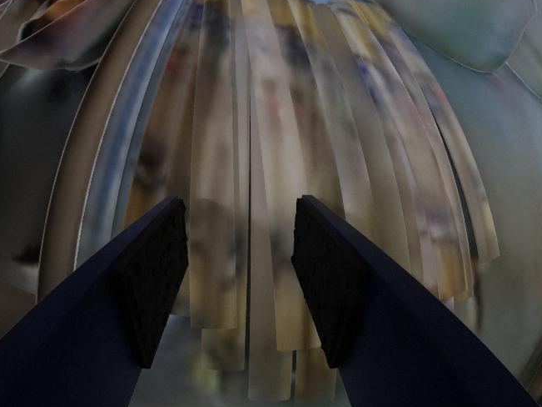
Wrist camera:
To face pixel (x=385, y=221) head-on, the hand should translate 61 millimeters right and 2 millimeters up.
Relative to where the gripper currently aims, pixel (x=351, y=70) lies 59 millimeters right and 72 millimeters up.
The left/right displacement of pixel (x=25, y=74) relative to the tool tip is 186 millimeters left.
The approach depth from the fingertips to pixel (x=351, y=70) is about 48 millimeters.
From where the picture was taken, pixel (x=385, y=221) is about 97 millimeters away.
Only counting the approach direction, pixel (x=25, y=74) is forward of the fingertip plane by 91 millimeters.
